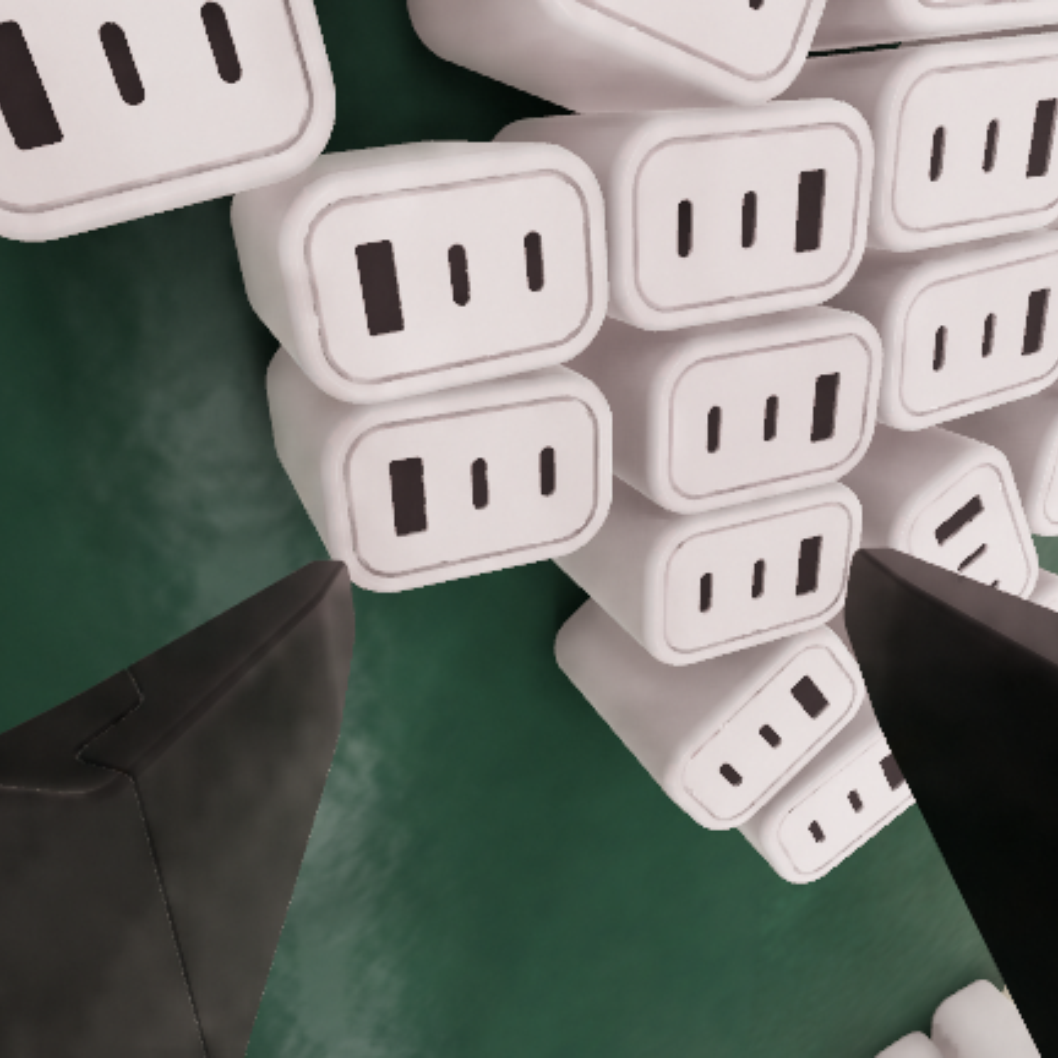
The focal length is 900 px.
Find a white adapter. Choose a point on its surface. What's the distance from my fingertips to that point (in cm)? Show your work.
Where the fingertips would meet: at (597, 595), depth: about 11.1 cm
White adapter: at (961, 123), depth: about 13.7 cm
Ahead = object depth - fingertip depth = 13.7 - 11.1 = 2.6 cm
Right of the fingertips: about 5.8 cm
Down from the fingertips: about -7.0 cm
Total distance = sqrt(ahead^2 + right^2 + down^2) = sqrt(2.6^2 + 5.8^2 + (-7.0)^2) = 9.5 cm
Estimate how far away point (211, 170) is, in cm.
10.2
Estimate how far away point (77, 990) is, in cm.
5.5
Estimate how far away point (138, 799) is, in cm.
6.1
